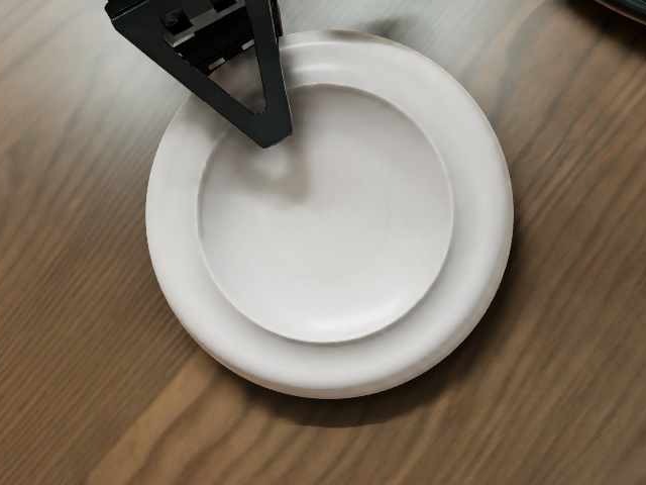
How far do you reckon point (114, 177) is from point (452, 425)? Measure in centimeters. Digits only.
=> 23.6
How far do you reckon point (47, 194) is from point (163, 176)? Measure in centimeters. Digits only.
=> 11.8
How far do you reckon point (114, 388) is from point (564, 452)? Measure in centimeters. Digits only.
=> 23.2
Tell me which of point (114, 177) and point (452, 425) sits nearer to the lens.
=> point (452, 425)
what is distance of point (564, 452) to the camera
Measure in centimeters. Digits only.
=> 30.0
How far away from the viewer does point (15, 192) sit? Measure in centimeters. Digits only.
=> 39.4
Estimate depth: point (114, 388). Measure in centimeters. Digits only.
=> 35.1
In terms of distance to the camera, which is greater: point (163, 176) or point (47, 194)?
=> point (47, 194)
